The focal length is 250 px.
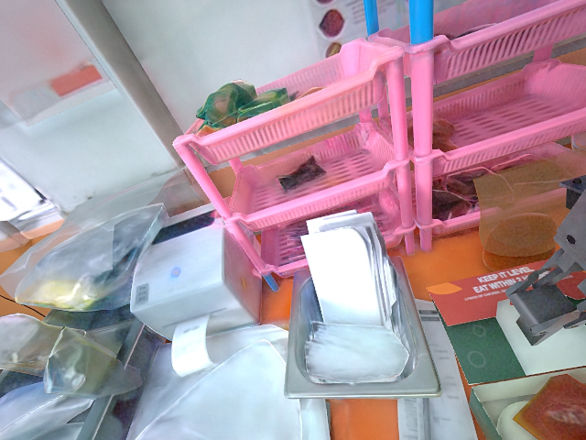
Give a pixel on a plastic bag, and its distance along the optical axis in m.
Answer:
(96, 363), 0.331 m

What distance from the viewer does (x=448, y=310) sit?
0.30m

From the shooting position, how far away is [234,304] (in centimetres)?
41.6

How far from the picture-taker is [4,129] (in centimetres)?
50.7

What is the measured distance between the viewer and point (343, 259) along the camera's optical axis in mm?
349

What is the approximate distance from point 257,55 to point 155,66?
216 mm

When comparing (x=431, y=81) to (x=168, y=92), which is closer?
(x=431, y=81)

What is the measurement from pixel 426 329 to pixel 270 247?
324 mm

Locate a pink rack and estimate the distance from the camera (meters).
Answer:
(357, 171), 0.471 meters

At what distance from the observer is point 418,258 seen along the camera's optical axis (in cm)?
46.8

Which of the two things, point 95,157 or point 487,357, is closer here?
point 487,357

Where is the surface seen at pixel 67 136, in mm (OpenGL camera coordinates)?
(-458, 170, -517)

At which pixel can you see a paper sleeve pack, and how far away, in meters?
(383, 279), 0.344 meters

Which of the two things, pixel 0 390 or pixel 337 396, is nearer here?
pixel 337 396

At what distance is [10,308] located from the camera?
92.1 cm

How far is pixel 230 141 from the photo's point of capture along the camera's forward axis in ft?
1.10

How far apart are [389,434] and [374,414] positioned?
2.4 cm

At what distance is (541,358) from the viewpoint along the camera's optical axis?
10.56 inches

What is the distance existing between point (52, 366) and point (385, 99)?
62.4 cm

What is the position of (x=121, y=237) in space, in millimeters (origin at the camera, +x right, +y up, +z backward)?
(-301, -31, -447)
